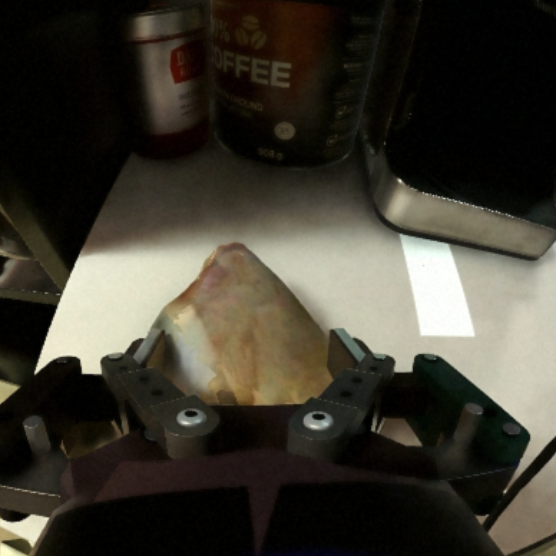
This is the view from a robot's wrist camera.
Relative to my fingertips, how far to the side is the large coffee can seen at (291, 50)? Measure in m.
The arm's lateral step to align the jaws with the large coffee can seen at (291, 50) is 0.034 m to the right.
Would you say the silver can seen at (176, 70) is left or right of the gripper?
The silver can seen at (176, 70) is positioned to the gripper's left.
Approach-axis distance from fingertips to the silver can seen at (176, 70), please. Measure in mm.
The fingertips would draw level with the silver can seen at (176, 70) after a forward move of 100 mm.
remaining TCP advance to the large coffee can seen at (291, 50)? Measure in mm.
The large coffee can seen at (291, 50) lies ahead of the gripper tips, along the gripper axis, by 69 mm.
